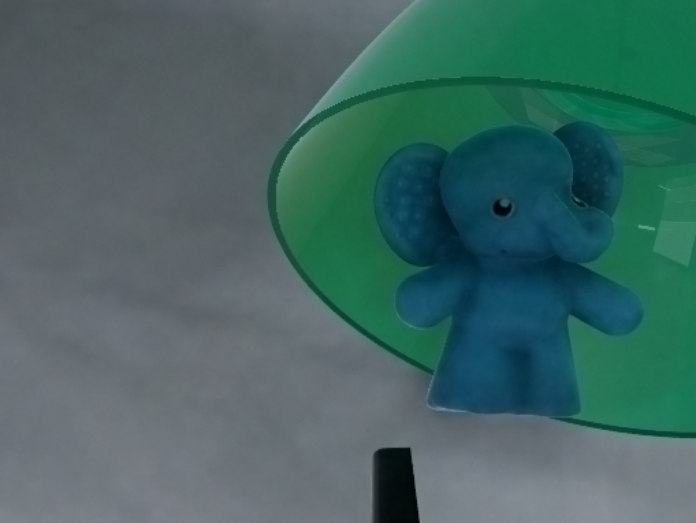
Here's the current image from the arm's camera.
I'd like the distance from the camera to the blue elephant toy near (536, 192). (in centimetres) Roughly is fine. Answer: approx. 26 centimetres
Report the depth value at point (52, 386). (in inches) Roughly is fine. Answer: approx. 11 inches
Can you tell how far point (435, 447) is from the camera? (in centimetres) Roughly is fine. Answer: approx. 30 centimetres
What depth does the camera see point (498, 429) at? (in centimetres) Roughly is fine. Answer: approx. 30 centimetres
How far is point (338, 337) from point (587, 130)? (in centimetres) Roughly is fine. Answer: approx. 10 centimetres
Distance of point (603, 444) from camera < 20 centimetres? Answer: no
